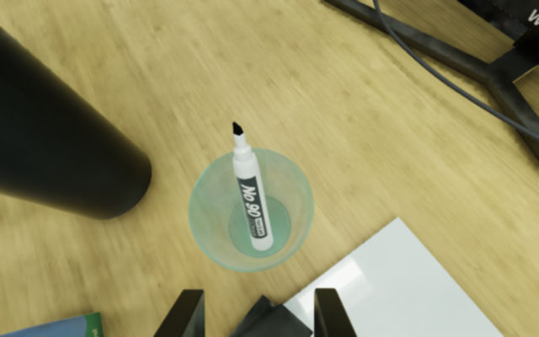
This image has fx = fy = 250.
Sideways move to line up with the spot at pixel (34, 305), please. In inches, please.
7.7 inches to the left
Check whether the end effector's approach axis comes within 2 inches of the white marker located at (254, 191).
yes
Shift the hand to face the spot at pixel (205, 78): how much over and up or down? In inches, please.
2.9 inches to the left and 5.9 inches up
From fingertips to the spot at pixel (493, 310), what's the distance? In inches, please.
approx. 8.8 inches
If I'm looking through this camera, how far away is the white marker located at (254, 191)? In inches, please.
approx. 6.6 inches
how far forward along the tool axis is the spot at pixel (205, 78) relative to the finger tips
In inches, please.
approx. 8.7 inches
